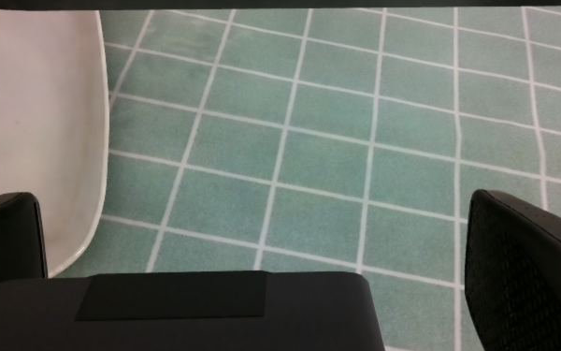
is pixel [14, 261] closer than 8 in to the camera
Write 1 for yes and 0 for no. 1
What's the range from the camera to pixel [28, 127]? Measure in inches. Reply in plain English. Close to 13.5 in.
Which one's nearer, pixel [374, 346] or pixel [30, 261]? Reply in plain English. Going with pixel [374, 346].
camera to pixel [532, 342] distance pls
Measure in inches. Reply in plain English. I'd say 4.0 in.
